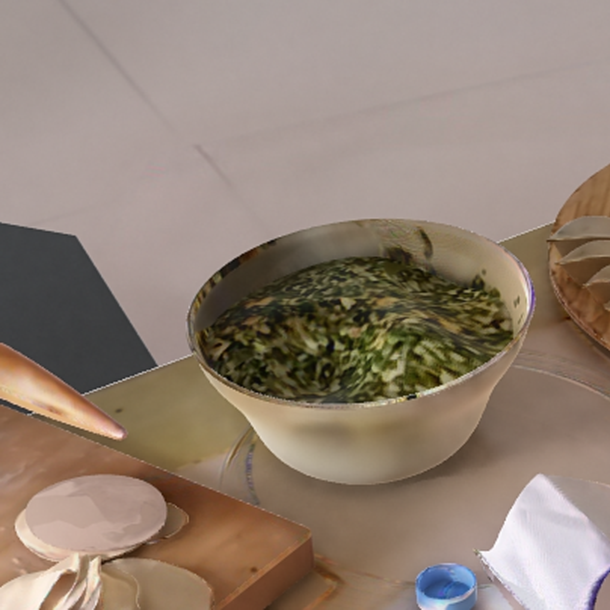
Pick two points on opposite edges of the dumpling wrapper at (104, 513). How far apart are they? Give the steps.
Actual span ≈ 8.1 cm
Opposite edges: (26, 513), (167, 513)
Apparent span = 167 - 26 = 141 px
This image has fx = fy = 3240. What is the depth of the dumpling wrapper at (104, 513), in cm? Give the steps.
Depth = focal length × actual span / apparent span = 3240 × 8.1 / 141 = 186.1 cm
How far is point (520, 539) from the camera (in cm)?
177.1
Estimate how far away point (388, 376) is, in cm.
185.3
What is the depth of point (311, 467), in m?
1.868
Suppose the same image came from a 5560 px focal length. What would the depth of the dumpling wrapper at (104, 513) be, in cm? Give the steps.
Depth = focal length × actual span / apparent span = 5560 × 8.1 / 141 = 319.4 cm
